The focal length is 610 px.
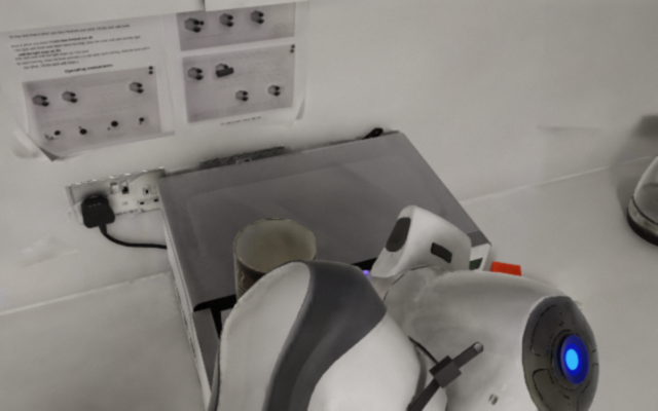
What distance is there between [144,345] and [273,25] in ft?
1.847

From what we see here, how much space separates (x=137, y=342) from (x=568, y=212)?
0.923 meters

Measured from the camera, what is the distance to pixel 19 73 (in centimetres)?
79.3

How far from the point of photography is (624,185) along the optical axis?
1.410m

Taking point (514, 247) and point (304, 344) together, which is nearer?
point (304, 344)

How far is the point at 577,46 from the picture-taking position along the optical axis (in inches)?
45.26

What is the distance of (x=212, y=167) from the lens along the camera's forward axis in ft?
3.318

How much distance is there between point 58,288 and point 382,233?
586 mm

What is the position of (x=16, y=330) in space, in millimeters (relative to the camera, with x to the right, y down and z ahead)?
(-526, 210, 1026)

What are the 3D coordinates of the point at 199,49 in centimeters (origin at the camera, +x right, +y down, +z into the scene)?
(-18.3, -22.1, 86.6)

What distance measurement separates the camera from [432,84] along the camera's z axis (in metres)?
1.076

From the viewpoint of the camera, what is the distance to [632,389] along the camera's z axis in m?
1.011

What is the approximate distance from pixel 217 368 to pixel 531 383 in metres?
0.163

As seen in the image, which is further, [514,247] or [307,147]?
[514,247]

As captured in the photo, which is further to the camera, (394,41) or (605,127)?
(605,127)

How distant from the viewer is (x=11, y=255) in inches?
38.50

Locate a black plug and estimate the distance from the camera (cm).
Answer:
(94,217), 96.1 cm

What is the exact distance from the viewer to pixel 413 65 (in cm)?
103.1
